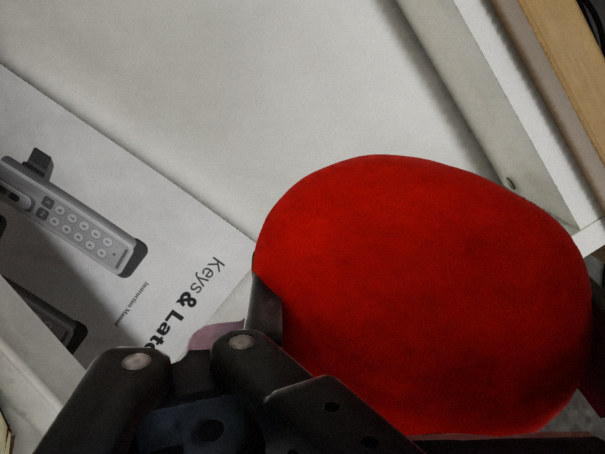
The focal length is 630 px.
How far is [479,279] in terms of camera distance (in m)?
0.12

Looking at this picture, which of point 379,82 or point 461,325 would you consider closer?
point 461,325

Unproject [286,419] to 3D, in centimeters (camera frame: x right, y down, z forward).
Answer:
(-0.2, 2.8, 9.1)

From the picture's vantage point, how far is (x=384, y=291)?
124 millimetres

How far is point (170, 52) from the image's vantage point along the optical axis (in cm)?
34.7

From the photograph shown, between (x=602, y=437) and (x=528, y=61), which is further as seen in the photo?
(x=602, y=437)

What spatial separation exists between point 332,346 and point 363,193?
0.03 m

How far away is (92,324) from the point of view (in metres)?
0.39

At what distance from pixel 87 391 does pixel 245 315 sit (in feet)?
0.96

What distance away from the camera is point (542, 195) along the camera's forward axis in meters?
0.32

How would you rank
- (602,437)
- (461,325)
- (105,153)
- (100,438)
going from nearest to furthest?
(100,438) < (461,325) < (105,153) < (602,437)

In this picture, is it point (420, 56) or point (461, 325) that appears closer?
point (461, 325)

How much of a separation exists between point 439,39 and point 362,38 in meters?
0.05

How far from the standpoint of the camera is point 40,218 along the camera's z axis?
0.36m

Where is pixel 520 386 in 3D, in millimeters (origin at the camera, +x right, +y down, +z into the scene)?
(42, 31, 122)

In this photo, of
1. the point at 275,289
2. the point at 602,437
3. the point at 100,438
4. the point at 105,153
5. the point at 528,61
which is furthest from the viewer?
the point at 602,437

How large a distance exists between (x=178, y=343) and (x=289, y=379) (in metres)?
0.30

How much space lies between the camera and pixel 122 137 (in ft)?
1.17

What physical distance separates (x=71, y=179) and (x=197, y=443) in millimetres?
275

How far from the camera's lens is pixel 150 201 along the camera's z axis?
1.187 ft

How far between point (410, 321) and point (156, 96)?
0.883ft

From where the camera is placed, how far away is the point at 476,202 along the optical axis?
0.13 meters

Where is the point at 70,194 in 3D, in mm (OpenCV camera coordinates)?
(-132, -18, 360)
